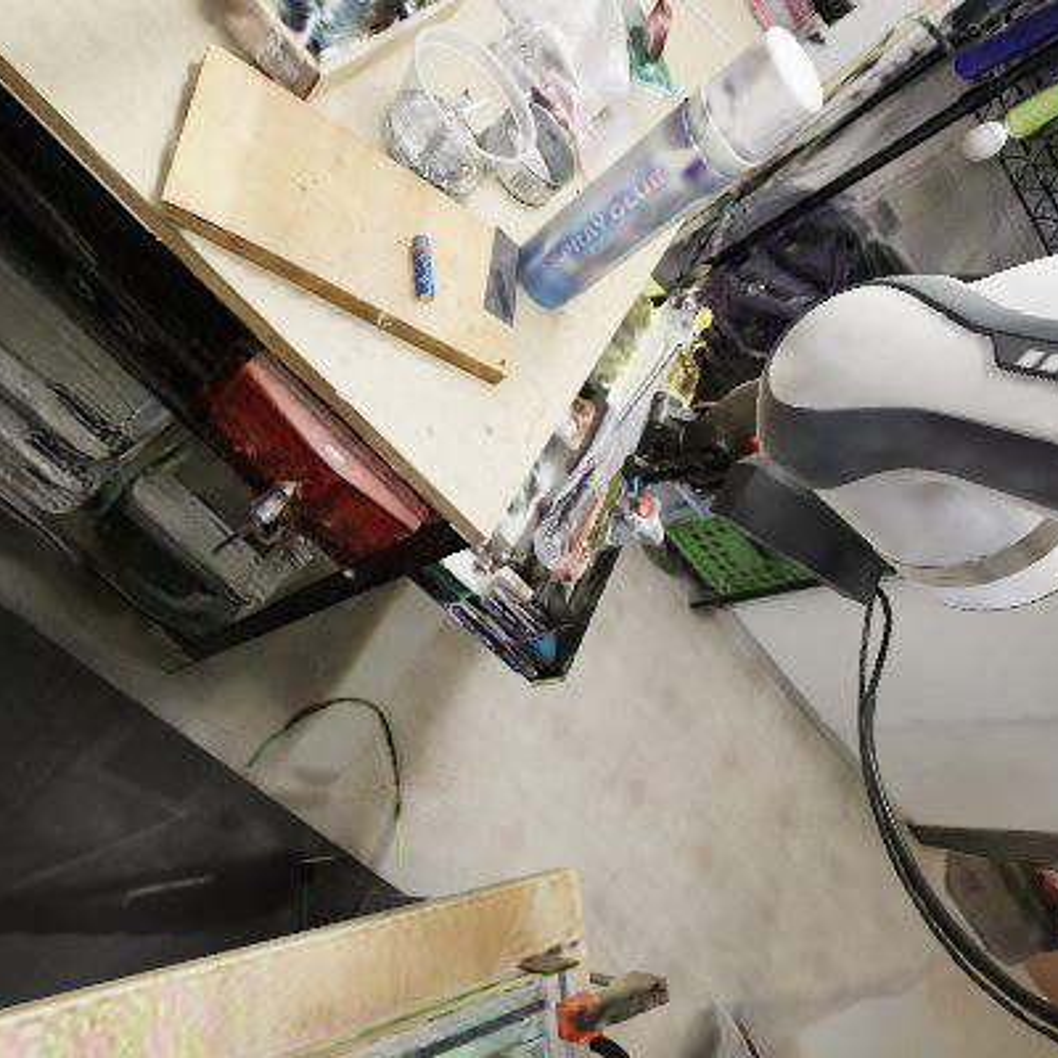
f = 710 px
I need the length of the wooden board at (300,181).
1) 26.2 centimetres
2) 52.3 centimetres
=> 1
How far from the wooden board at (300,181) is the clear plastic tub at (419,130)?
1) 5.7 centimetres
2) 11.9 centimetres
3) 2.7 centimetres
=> 2
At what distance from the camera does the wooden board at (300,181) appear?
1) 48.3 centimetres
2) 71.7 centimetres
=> 1
